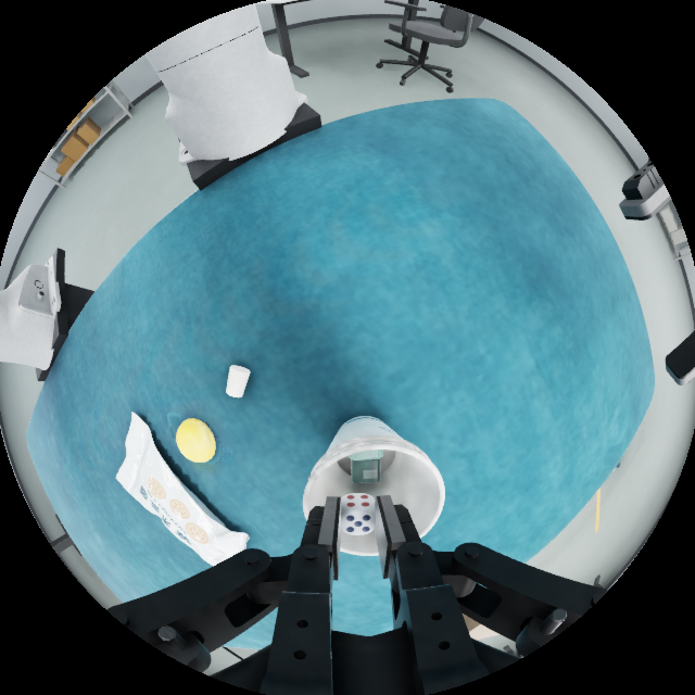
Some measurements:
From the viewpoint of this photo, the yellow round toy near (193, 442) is 18.8 centimeters away.
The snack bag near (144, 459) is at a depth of 19.2 centimeters.
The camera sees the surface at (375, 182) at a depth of 21.7 centimeters.
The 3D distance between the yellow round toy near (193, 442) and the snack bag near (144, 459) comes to 9.5 centimeters.
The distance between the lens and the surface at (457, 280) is 21.3 centimeters.
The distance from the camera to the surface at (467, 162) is 21.9 centimeters.
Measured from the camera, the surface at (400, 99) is 98.8 centimeters away.
